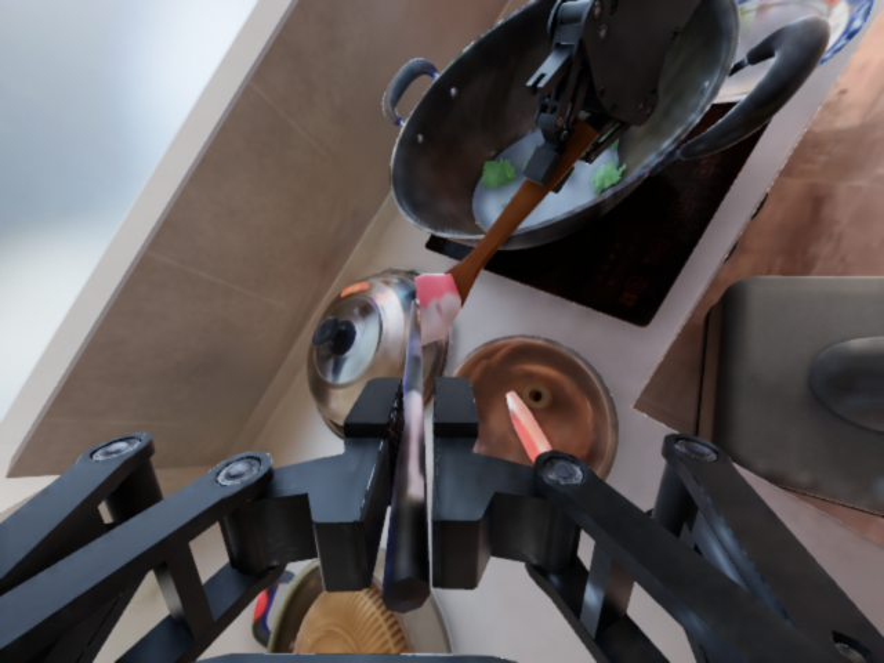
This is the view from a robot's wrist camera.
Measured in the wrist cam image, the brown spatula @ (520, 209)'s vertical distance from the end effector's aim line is 6.4 centimetres up.
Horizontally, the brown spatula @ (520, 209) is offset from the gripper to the right.
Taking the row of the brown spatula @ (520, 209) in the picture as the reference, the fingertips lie below it.
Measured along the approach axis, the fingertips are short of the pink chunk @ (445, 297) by 17.8 centimetres.
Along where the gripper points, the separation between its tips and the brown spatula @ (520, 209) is 15.5 centimetres.
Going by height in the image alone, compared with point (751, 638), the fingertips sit higher.
